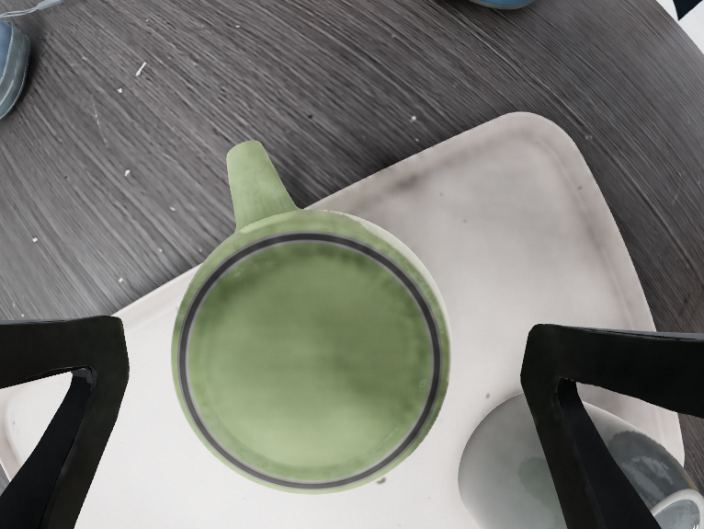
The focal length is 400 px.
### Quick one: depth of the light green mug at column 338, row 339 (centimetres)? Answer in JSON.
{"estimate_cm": 7.8}

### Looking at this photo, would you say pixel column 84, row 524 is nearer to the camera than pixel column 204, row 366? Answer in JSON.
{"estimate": false}

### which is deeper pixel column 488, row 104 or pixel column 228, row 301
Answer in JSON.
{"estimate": "pixel column 488, row 104"}

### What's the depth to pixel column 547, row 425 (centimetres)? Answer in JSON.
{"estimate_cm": 7.1}

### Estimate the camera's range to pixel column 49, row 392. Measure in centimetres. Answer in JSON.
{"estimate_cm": 16.6}

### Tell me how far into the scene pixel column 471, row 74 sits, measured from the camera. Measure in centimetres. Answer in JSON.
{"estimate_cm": 20.2}

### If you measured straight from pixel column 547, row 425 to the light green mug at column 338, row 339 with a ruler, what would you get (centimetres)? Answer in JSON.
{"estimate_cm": 4.8}

